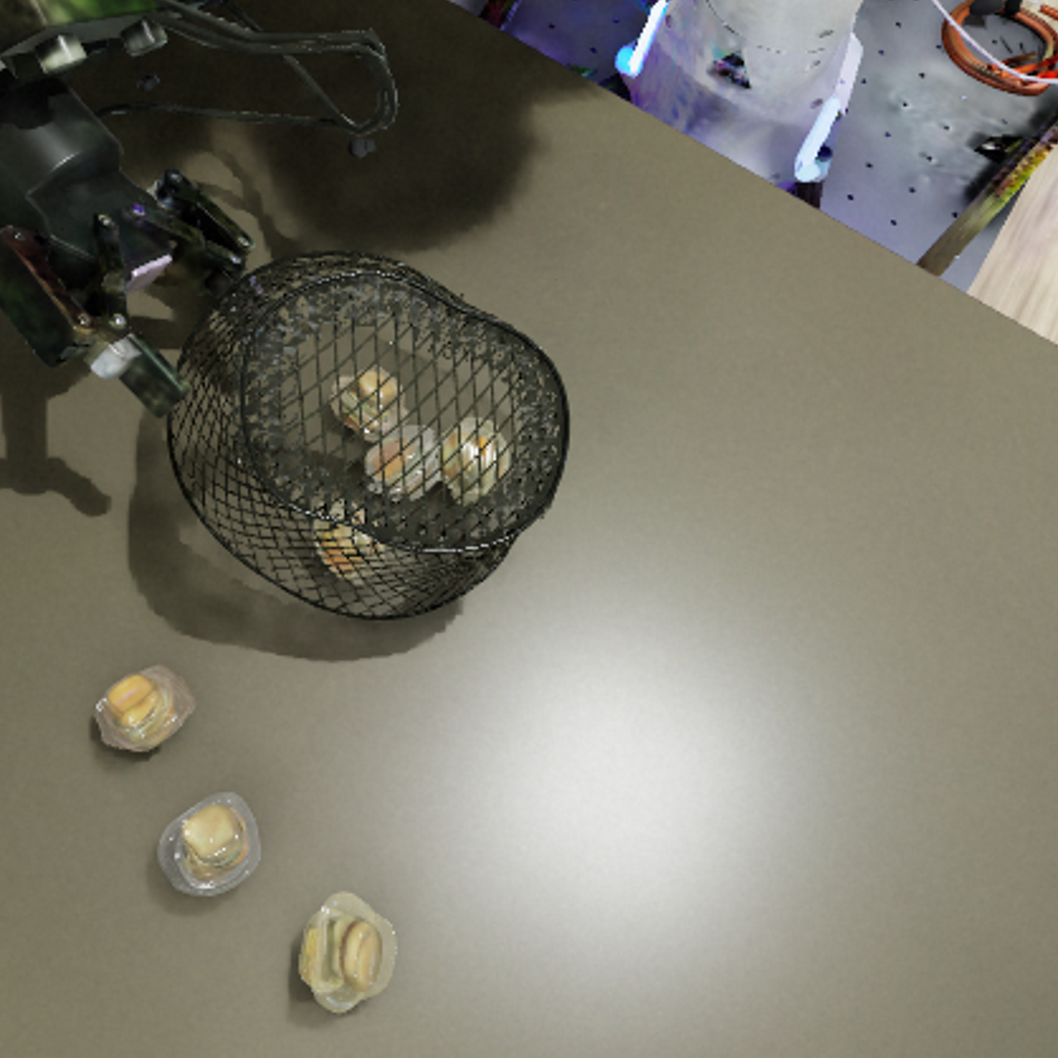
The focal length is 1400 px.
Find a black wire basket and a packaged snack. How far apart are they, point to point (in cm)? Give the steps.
Black wire basket: pixel (504, 332), depth ≈ 64.4 cm
Packaged snack: pixel (213, 839), depth ≈ 62.1 cm
Difference in the image plane ≈ 26.0 cm
Depth difference = 64.4 - 62.1 = 2.3 cm
Distance = sqrt(difference in the image plane^2 + depth difference^2) = sqrt(26.0^2 + 2.3^2) = 26.1 cm
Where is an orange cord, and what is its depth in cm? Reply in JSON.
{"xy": [1033, 21], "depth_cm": 123.5}
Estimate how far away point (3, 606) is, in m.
0.683
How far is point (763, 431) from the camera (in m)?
0.809
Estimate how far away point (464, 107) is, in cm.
87.3
